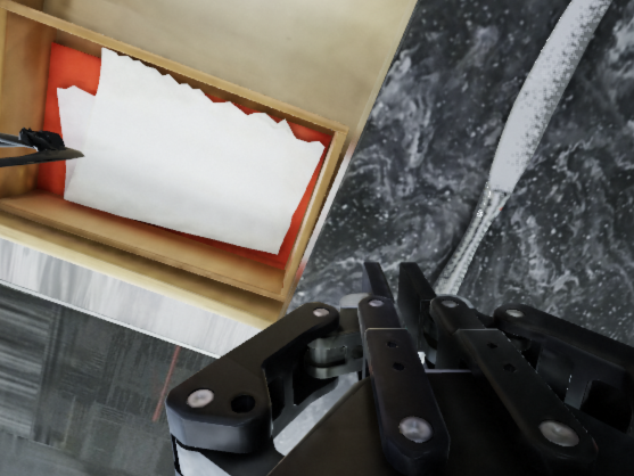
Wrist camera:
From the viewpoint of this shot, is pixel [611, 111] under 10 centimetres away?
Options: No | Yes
No
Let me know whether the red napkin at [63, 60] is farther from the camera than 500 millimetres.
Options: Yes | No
No
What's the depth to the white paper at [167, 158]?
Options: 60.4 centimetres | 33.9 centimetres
33.9 centimetres
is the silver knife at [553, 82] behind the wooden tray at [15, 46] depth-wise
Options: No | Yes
No
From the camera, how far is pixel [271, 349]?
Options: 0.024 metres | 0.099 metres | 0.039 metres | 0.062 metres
0.099 metres
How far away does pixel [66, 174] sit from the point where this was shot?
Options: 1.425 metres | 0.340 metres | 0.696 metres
0.340 metres
